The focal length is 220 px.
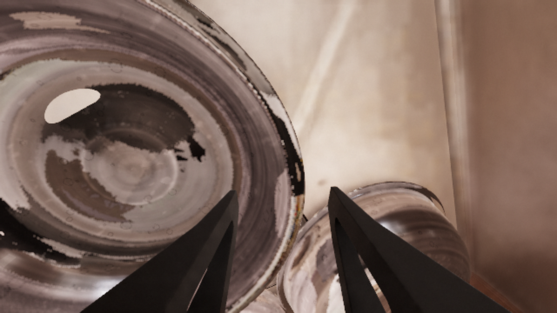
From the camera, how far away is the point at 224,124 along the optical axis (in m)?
0.149

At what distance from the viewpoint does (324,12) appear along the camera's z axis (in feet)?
0.467

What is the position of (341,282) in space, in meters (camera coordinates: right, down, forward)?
(0.027, 0.053, 0.094)

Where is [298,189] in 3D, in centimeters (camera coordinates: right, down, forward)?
(1.1, 1.7, 11.6)

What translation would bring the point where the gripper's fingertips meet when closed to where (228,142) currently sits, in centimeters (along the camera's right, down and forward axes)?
(-3.7, -3.1, 4.1)

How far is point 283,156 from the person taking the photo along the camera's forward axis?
0.363ft

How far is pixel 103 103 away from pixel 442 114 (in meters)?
0.252

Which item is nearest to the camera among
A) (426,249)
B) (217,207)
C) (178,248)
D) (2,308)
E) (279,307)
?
(178,248)

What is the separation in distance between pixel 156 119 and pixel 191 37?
7.6cm

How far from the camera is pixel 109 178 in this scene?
149 millimetres

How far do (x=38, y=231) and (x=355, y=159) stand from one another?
0.234m

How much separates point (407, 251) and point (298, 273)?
0.526 ft

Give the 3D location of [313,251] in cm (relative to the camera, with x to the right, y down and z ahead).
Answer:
(3.0, 8.2, 19.3)

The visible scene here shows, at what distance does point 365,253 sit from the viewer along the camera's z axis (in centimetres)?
6.9

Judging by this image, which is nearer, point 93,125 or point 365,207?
point 93,125

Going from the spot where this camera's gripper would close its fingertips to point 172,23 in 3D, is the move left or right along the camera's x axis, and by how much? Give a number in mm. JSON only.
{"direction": "left", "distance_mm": 41}

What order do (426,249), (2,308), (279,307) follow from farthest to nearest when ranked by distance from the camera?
(279,307) > (426,249) > (2,308)

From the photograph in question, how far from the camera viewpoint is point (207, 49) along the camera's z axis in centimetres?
8.7

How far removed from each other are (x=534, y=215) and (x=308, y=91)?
207 millimetres

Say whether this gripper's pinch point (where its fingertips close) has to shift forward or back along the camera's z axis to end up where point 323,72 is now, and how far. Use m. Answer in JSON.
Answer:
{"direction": "forward", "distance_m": 0.044}

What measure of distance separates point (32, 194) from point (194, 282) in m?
0.154

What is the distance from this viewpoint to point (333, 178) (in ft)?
0.654

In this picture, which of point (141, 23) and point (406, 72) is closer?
point (141, 23)

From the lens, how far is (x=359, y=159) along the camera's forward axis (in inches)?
7.70

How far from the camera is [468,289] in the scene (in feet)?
0.160

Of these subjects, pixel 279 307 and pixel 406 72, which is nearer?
pixel 406 72

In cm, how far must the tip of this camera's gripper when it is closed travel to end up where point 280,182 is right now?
1.4
